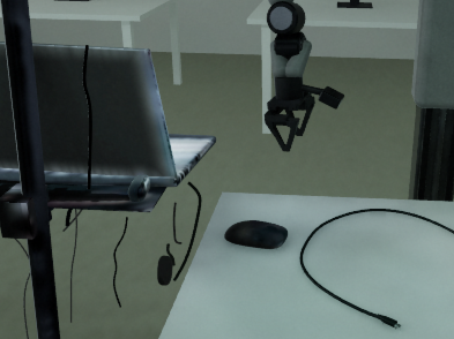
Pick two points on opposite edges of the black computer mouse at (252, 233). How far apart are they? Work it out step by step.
Physical span ≈ 11.1 cm
Edge pixels: (226, 230), (286, 237)
Span in pixels = √((286 - 226)² + (237 - 230)²) = 60 px
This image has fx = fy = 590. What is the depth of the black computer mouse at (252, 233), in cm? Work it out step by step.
Distance = focal length · physical span / span in pixels = 590 · 11.1 / 60 = 109.2 cm
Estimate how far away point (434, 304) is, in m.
0.92
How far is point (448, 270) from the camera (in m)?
1.01
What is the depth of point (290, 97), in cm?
117.1
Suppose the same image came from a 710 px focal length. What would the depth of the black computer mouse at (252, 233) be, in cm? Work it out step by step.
Distance = focal length · physical span / span in pixels = 710 · 11.1 / 60 = 131.3 cm
